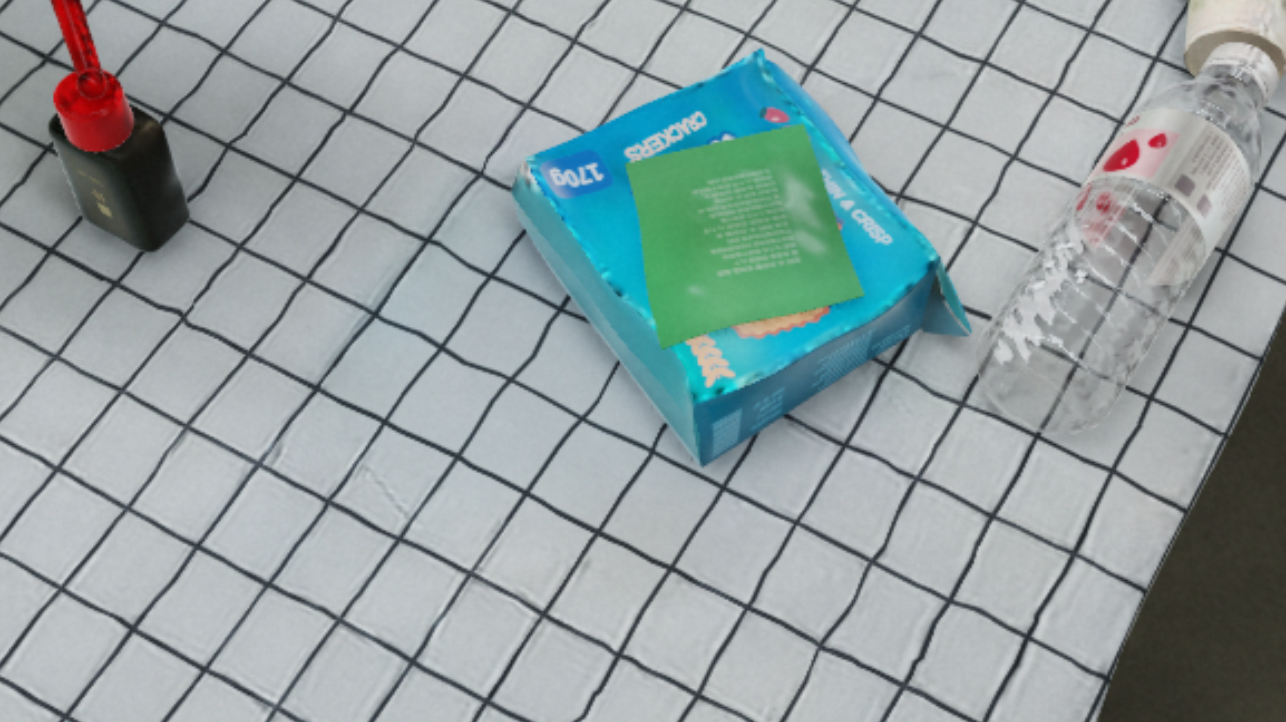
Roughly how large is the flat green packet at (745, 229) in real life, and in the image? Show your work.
Real size ≈ 8.9 cm
Opposite edges: (644, 256), (831, 207)
Apparent size = √((831 - 644)² + (256 - 207)²) = 193 px
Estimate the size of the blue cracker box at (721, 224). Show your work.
Real size ≈ 16.1 cm
Opposite edges: (659, 98), (808, 398)
Apparent size = √((808 - 659)² + (398 - 98)²) = 335 px
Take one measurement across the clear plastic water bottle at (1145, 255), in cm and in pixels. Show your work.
Real size ≈ 6.6 cm
Opposite edges: (1067, 206), (1189, 284)
Apparent size = √((1189 - 1067)² + (284 - 206)²) = 145 px
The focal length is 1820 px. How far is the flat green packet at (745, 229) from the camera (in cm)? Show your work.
Distance = focal length × real size / apparent size = 1820 × 8.9 / 193 = 83.9 cm
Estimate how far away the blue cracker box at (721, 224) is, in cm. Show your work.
Distance = focal length × real size / apparent size = 1820 × 16.1 / 335 = 87.5 cm
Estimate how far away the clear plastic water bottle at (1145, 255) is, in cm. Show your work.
Distance = focal length × real size / apparent size = 1820 × 6.6 / 145 = 82.8 cm
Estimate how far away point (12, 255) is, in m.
0.871
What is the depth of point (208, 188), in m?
0.890
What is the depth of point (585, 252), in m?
0.815
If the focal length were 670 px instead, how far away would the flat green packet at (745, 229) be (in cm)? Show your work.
Distance = focal length × real size / apparent size = 670 × 8.9 / 193 = 30.9 cm
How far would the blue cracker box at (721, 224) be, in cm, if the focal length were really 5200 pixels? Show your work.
Distance = focal length × real size / apparent size = 5200 × 16.1 / 335 = 249.9 cm
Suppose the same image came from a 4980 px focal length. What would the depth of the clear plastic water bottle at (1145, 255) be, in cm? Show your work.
Distance = focal length × real size / apparent size = 4980 × 6.6 / 145 = 226.7 cm
